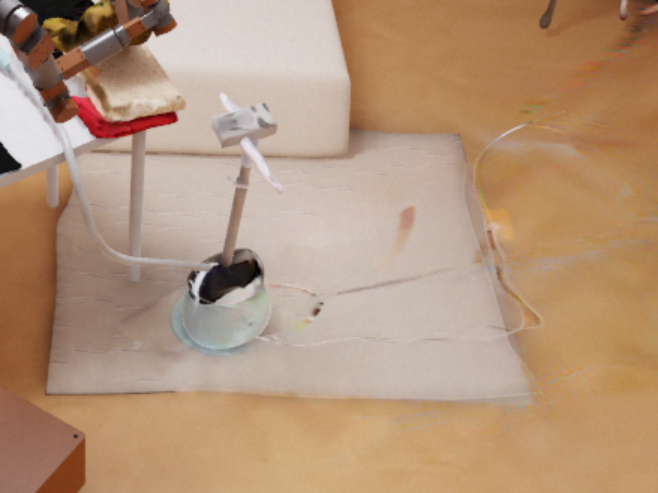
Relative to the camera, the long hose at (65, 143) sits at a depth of 2.85 meters.
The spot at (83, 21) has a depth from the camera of 2.83 meters.
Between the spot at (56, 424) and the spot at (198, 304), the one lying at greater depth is the spot at (198, 304).
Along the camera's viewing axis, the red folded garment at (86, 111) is 2.94 meters out.
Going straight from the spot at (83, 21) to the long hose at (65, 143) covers 0.32 meters.
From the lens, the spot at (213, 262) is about 3.32 meters away.
